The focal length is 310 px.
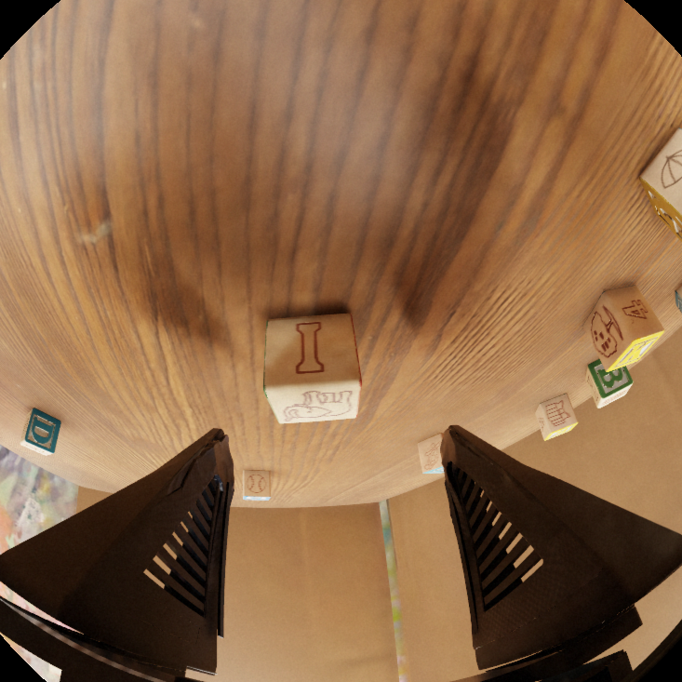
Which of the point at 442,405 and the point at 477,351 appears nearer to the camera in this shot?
the point at 477,351

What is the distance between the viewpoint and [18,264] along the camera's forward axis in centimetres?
6.5

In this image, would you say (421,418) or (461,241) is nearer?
(461,241)

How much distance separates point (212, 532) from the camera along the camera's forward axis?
72 mm

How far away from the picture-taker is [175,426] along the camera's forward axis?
0.19 meters

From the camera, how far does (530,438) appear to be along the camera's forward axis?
335 mm

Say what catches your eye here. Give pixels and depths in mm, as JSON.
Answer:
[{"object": "cube", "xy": [251, 488], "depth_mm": 288}, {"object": "alphabet block", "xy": [309, 363], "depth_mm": 97}]

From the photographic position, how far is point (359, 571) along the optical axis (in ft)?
2.03

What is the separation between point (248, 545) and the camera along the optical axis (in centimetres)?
59.7

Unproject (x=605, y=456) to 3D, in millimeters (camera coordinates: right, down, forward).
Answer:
(280, 121, 225)

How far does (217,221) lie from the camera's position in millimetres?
75

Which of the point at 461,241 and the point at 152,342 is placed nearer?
the point at 461,241

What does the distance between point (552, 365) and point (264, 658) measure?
82.6 cm

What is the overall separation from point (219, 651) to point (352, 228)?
86.0 centimetres

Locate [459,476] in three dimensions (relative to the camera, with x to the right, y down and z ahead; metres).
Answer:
(0.035, 0.041, 0.081)

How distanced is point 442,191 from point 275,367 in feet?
0.24

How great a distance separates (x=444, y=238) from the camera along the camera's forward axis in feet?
0.29

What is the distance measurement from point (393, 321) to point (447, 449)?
5.3 centimetres
